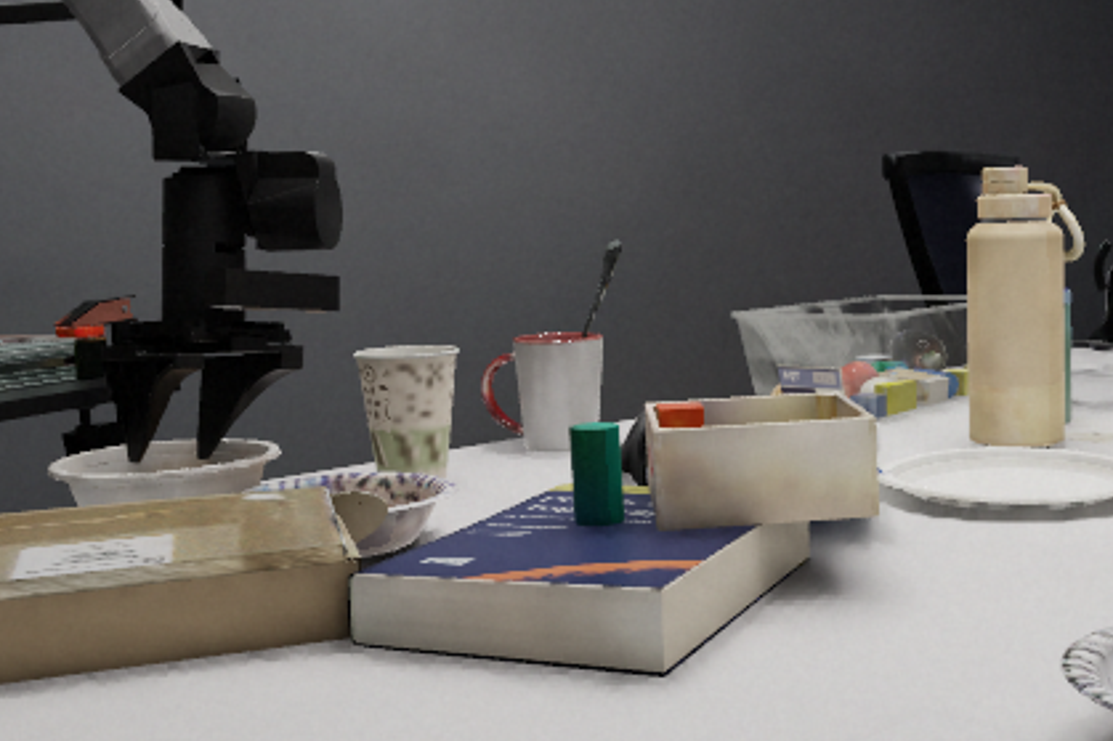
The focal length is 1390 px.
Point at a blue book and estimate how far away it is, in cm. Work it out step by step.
Location: (418, 598)
Edge pixels: (393, 556), (767, 593)
Size in pixels = √((767 - 393)² + (593 - 556)²) = 376 px
True size ≈ 21.3 cm
Depth = focal length · true size / size in pixels = 1390 · 21.3 / 376 = 78.7 cm
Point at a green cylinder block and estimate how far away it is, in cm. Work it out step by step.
Location: (588, 444)
Edge pixels: (593, 422), (599, 525)
Size in pixels = √((599 - 593)² + (525 - 422)²) = 103 px
True size ≈ 6.2 cm
Depth = focal length · true size / size in pixels = 1390 · 6.2 / 103 = 83.7 cm
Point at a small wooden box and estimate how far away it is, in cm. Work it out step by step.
Location: (830, 479)
Edge pixels: (648, 467), (876, 452)
Size in pixels = √((876 - 648)² + (467 - 452)²) = 228 px
True size ≈ 13.3 cm
Depth = focal length · true size / size in pixels = 1390 · 13.3 / 228 = 81.1 cm
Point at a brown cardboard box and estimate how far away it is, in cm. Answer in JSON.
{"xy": [3, 567], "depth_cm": 71.6}
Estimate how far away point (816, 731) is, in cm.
60.7
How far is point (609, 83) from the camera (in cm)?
279.8
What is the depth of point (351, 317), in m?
2.437
